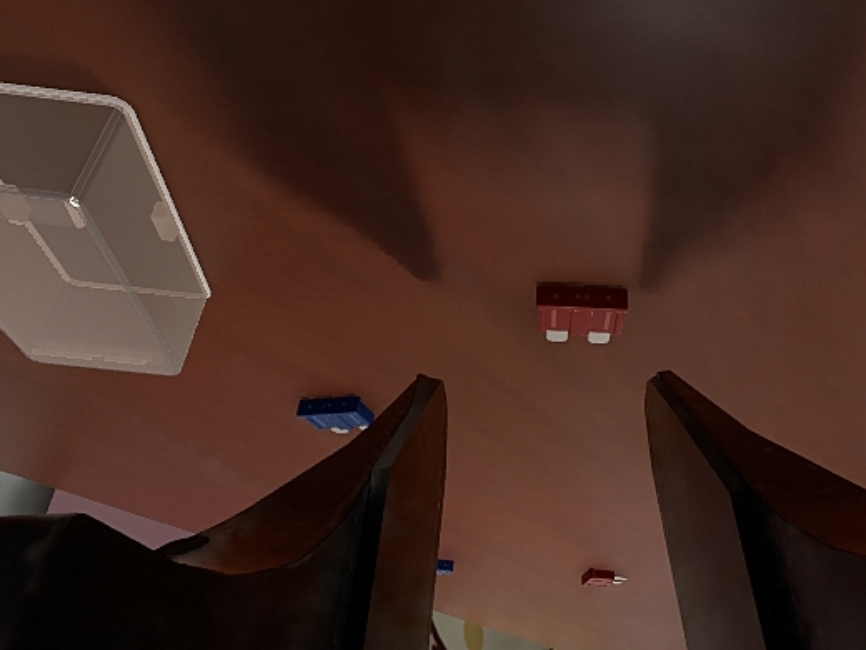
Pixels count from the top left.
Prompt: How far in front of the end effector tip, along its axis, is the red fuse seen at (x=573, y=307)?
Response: 0.017 meters

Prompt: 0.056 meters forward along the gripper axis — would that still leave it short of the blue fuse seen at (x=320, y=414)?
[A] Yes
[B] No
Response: [B]

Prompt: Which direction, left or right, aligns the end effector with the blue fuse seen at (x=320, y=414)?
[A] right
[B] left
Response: [B]

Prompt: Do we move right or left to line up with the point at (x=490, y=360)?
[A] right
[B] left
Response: [B]

